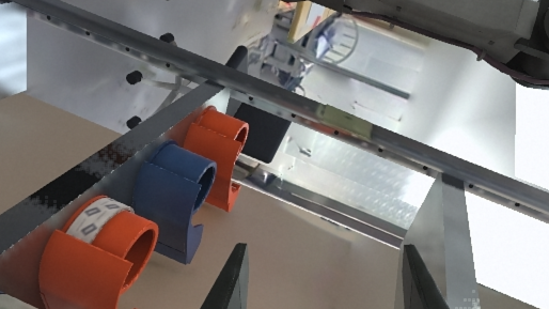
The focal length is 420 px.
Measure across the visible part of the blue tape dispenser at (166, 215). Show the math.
Actual span ≈ 14.6 cm
Opposite edges: (158, 253), (182, 147)
Span in pixels = √((182 - 158)² + (253 - 147)²) = 109 px
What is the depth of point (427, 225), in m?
0.611
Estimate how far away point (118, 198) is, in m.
0.465
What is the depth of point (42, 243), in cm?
36.4
